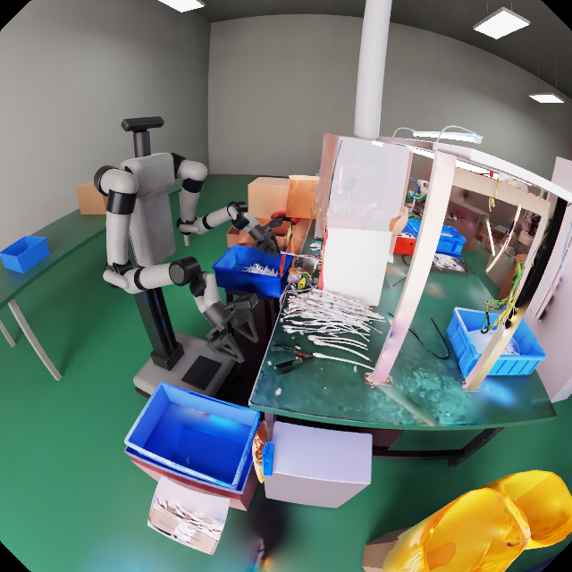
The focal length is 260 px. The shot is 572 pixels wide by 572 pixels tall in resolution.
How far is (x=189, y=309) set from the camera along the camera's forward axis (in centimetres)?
206.1

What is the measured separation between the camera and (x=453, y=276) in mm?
1212

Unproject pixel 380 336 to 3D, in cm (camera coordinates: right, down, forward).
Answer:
(31.7, 17.0, 83.8)

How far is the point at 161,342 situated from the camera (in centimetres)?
122.3

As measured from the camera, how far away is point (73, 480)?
2.594 feet

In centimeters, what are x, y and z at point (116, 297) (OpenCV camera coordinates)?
(-159.3, 10.5, 213.2)

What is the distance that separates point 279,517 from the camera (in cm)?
86.2

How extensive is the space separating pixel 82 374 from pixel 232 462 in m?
1.356

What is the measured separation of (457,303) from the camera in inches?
39.77

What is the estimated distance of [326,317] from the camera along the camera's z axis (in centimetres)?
87.2

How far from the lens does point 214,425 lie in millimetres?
908

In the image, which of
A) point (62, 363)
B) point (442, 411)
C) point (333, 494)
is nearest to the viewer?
point (442, 411)

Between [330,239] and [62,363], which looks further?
[62,363]

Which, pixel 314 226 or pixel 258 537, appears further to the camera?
pixel 314 226

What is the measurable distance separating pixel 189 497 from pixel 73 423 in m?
1.063

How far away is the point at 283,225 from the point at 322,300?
1045 mm

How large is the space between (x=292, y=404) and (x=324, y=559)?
2.888 feet
